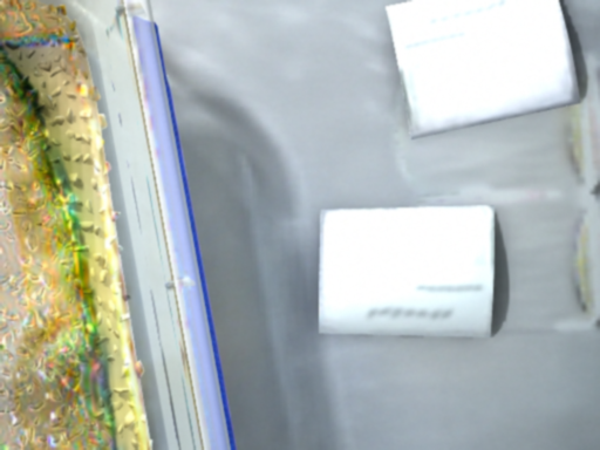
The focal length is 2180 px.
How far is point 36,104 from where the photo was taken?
0.961m

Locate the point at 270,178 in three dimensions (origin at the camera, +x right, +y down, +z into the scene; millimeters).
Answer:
(-14, -21, 1003)

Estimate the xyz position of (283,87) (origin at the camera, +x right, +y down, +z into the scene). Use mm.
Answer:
(-8, -63, 1006)

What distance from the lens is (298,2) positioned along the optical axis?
1.008 meters

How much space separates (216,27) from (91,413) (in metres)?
0.188

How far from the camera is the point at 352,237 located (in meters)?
0.992

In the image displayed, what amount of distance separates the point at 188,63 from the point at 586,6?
185 mm

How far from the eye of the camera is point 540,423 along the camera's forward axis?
993mm

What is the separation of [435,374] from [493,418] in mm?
33

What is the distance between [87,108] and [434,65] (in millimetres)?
158

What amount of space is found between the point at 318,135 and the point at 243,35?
5.8 cm

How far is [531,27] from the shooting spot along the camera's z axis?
0.993m

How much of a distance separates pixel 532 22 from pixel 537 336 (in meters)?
0.143

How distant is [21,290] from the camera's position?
950mm

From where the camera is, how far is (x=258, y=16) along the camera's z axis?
3.307 ft

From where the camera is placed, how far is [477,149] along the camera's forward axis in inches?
39.45

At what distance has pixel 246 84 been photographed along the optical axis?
100.6 cm

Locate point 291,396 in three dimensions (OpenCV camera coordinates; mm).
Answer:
(-4, 78, 996)
